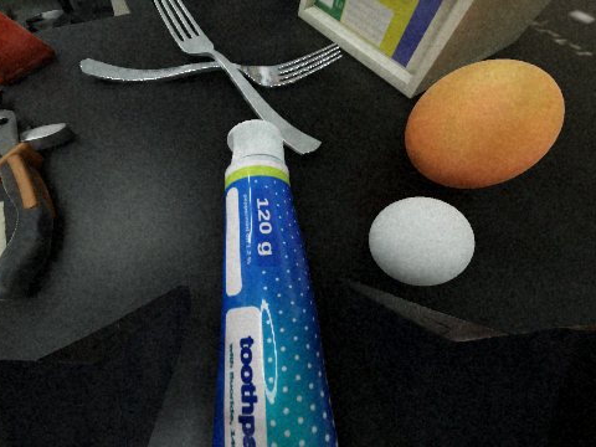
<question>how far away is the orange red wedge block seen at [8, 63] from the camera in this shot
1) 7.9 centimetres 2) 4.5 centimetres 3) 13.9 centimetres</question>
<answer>3)</answer>
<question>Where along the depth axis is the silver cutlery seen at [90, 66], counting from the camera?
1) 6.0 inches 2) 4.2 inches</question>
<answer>1)</answer>
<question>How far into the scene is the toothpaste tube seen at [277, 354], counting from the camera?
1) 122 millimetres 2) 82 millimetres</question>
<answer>2)</answer>
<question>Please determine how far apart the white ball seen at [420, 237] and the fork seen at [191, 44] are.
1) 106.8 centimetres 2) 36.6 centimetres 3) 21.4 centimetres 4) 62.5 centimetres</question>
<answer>3)</answer>
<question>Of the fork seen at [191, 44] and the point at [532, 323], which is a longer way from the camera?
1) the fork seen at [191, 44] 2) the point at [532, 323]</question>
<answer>1)</answer>
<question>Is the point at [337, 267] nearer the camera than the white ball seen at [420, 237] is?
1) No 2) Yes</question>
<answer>1)</answer>
